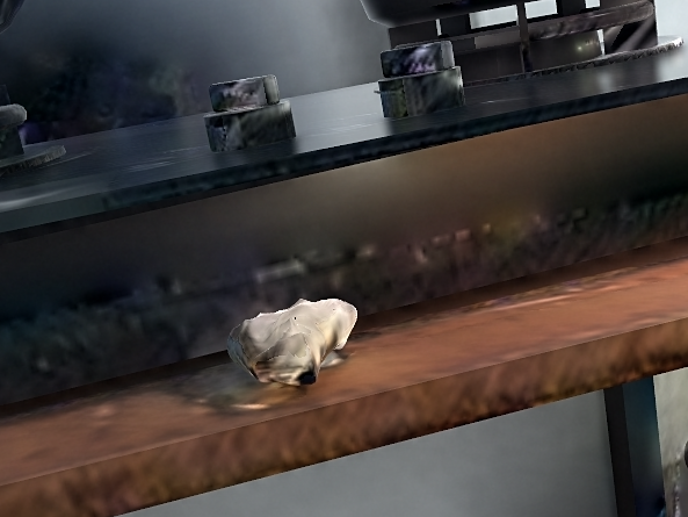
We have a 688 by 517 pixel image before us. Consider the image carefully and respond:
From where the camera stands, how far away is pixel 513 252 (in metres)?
0.415

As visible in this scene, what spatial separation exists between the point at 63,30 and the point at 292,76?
187 mm

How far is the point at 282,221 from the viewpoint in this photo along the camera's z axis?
37.9 cm

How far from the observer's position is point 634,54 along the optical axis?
0.526m

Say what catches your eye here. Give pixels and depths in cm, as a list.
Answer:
- small white rag (270, 357): 33.5 cm
- black gas stove (29, 291): 35.3 cm

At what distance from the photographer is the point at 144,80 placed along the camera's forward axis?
0.708 metres

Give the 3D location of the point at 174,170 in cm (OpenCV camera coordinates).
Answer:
(-6.8, -3.5, 34.9)

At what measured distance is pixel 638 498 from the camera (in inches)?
34.34

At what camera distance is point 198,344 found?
37.8 cm

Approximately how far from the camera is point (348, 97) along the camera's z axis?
619 mm

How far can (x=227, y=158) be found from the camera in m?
0.359

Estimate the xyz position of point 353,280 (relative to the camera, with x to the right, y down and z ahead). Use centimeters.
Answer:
(0.4, 1.0, 39.4)

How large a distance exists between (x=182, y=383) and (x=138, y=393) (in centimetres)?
1.9

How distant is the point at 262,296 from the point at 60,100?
0.389 metres
